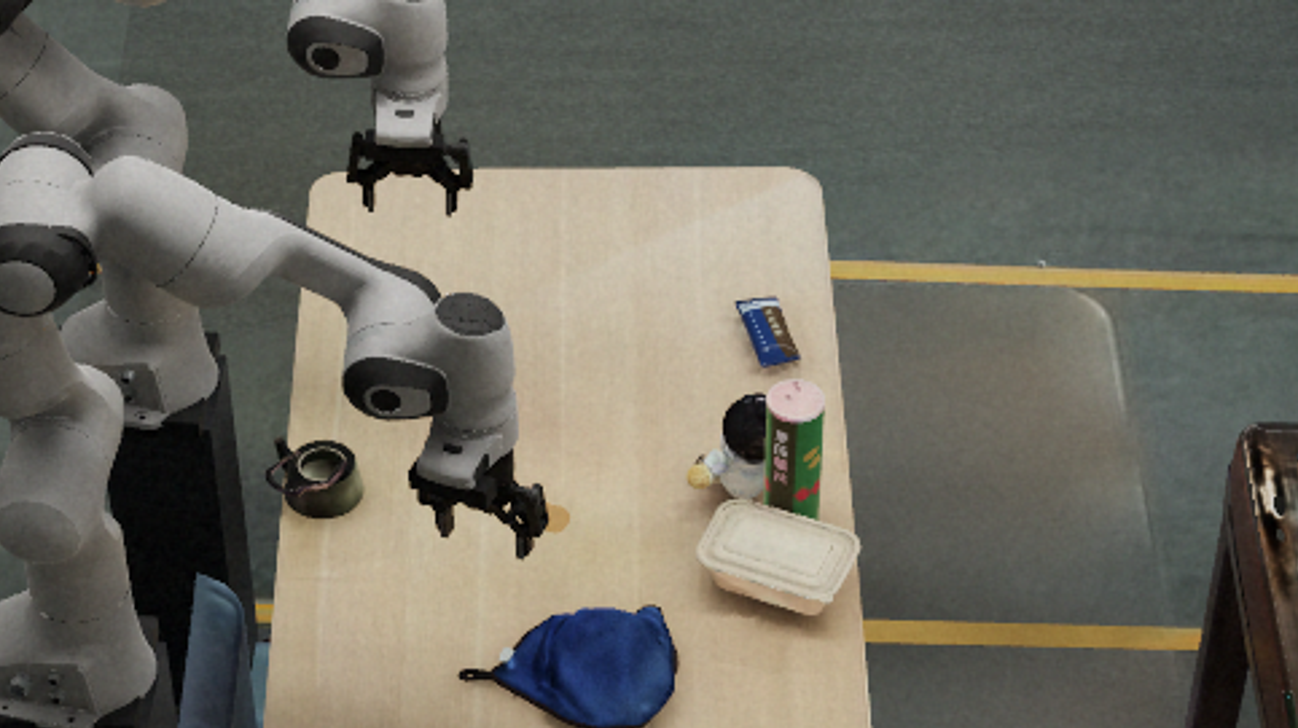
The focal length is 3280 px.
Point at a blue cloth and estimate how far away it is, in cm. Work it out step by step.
Pixel: (632, 654)
Edges: (459, 677), (677, 668)
Apparent size = sqrt((677 - 459)**2 + (677 - 668)**2) = 218 px
Physical size ~ 25.2 cm
Depth = focal length * physical size / apparent size = 3280 * 25.2 / 218 = 379.2 cm
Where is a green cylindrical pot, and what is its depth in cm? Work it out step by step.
Pixel: (331, 479)
Edges: (313, 518), (317, 440)
Apparent size = sqrt((317 - 313)**2 + (518 - 440)**2) = 78 px
Physical size ~ 9.8 cm
Depth = focal length * physical size / apparent size = 3280 * 9.8 / 78 = 412.1 cm
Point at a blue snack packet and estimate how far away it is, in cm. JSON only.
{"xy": [775, 347], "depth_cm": 417.4}
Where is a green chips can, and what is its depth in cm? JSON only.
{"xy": [804, 466], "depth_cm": 387.7}
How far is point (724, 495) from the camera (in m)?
4.02
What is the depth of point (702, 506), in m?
4.00
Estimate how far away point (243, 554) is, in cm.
437.8
